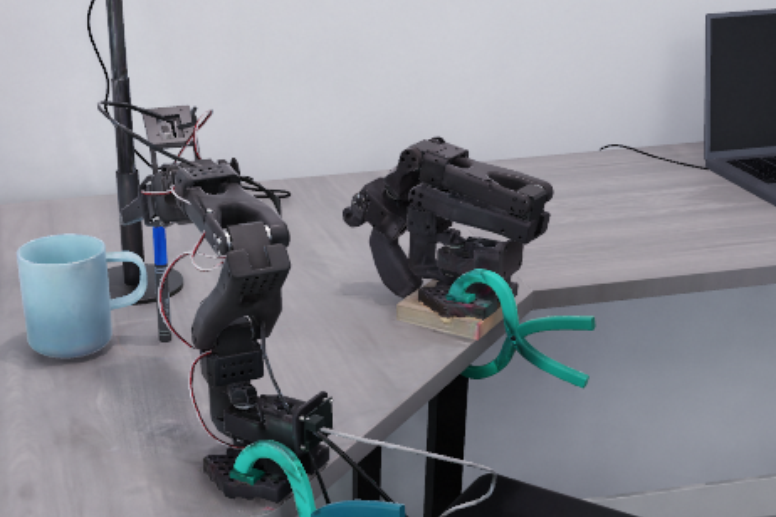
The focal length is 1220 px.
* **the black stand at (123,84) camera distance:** 1.36 m
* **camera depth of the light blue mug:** 1.26 m
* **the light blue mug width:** 0.13 m
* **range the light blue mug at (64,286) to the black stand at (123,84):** 0.26 m
